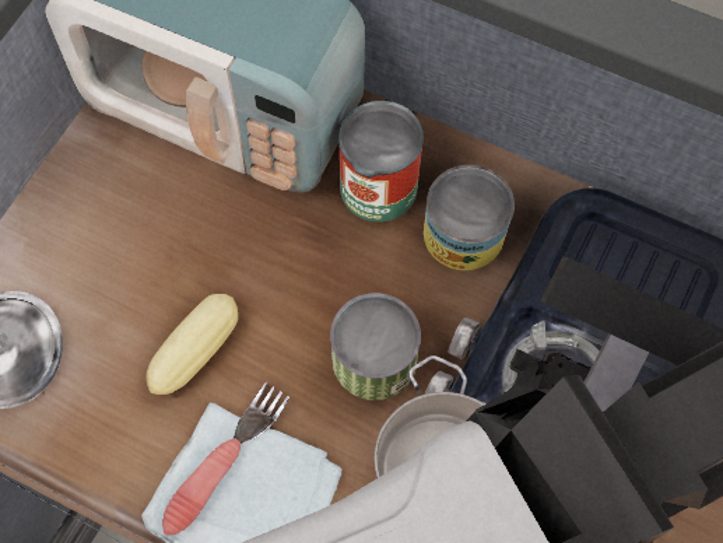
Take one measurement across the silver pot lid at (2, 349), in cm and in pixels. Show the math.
Real span ~ 9.3 cm
Edge pixels: (2, 292), (2, 408)
Span in the image = 408 - 292 = 116 px
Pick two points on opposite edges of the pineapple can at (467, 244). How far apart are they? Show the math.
Real span ~ 5.9 cm
Edge pixels: (423, 235), (500, 251)
Span in the image = sqrt((500 - 423)**2 + (251 - 235)**2) = 79 px
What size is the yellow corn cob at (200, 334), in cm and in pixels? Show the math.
Real span ~ 9.3 cm
Edge pixels: (149, 391), (233, 299)
Span in the image = sqrt((233 - 149)**2 + (391 - 299)**2) = 125 px
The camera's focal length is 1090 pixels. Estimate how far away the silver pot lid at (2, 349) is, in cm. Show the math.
Distance from the camera = focal length * real span / span in the image = 1090 * 9.3 / 116 = 87.4 cm
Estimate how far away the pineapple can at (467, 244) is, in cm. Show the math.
Distance from the camera = focal length * real span / span in the image = 1090 * 5.9 / 79 = 81.4 cm
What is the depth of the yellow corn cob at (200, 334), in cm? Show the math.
Distance from the camera = focal length * real span / span in the image = 1090 * 9.3 / 125 = 81.1 cm
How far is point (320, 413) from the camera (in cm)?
80.2
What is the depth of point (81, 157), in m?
0.895
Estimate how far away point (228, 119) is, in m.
0.804
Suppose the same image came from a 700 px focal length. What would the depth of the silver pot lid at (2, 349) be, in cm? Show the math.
Distance from the camera = focal length * real span / span in the image = 700 * 9.3 / 116 = 56.1 cm
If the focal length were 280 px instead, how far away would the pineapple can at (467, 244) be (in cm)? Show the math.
Distance from the camera = focal length * real span / span in the image = 280 * 5.9 / 79 = 20.9 cm
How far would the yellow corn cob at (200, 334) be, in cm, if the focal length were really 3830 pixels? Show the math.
Distance from the camera = focal length * real span / span in the image = 3830 * 9.3 / 125 = 285.0 cm
